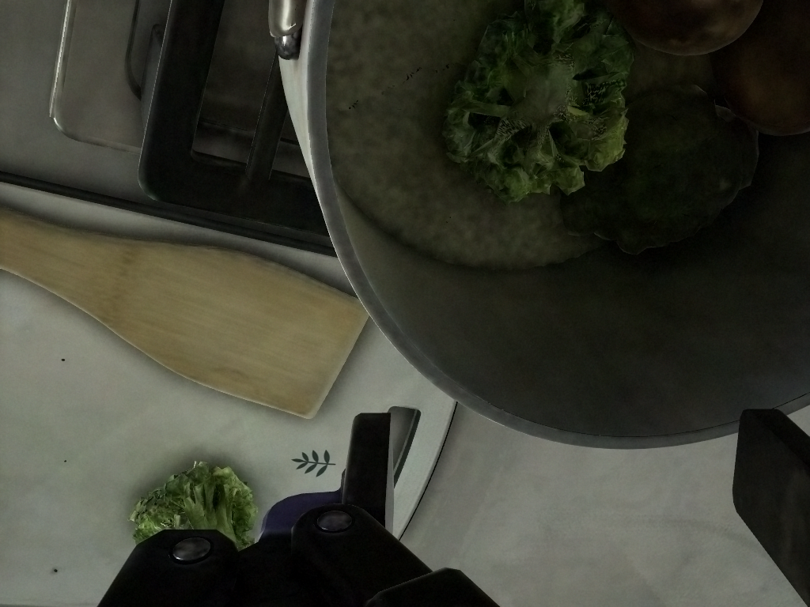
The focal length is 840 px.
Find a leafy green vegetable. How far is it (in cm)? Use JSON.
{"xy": [570, 73], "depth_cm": 24.6}
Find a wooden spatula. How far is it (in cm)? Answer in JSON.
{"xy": [224, 293], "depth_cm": 34.1}
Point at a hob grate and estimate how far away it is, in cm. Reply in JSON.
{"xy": [225, 186], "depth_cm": 28.8}
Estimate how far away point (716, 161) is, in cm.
28.1
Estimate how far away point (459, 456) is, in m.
0.43
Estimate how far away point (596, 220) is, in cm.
29.2
